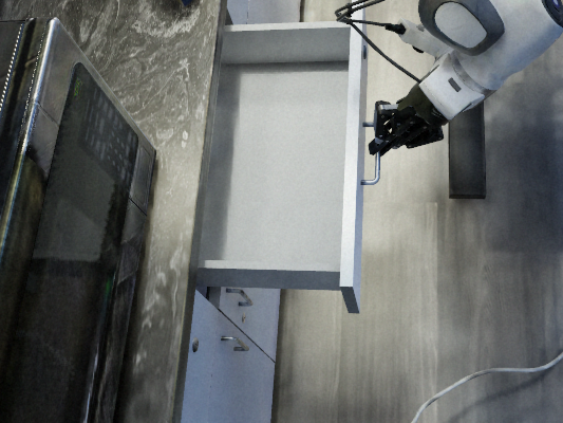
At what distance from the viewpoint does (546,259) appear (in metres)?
1.79

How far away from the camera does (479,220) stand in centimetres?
185.2

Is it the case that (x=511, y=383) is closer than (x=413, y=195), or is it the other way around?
(x=511, y=383)

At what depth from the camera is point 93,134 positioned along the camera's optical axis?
0.84 metres

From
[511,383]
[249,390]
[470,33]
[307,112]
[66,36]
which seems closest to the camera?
[66,36]

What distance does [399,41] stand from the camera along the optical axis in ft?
6.78

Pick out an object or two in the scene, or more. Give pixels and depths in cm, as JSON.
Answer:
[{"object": "cupboard door", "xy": [249, 381], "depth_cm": 143.8}]

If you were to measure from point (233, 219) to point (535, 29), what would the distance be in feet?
1.80

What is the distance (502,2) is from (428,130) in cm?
27.4

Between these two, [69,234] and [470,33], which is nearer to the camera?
[69,234]

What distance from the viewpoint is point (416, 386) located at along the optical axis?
1735 mm

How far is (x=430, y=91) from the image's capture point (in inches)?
37.88

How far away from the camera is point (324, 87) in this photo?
49.64 inches

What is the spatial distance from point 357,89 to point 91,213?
1.513 feet

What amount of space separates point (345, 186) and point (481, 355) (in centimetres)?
87.7

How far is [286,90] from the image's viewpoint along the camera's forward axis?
1.27m

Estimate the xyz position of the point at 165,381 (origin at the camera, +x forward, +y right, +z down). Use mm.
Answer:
(946, -152, 222)

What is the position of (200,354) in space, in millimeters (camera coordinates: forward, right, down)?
(1085, -122, 214)
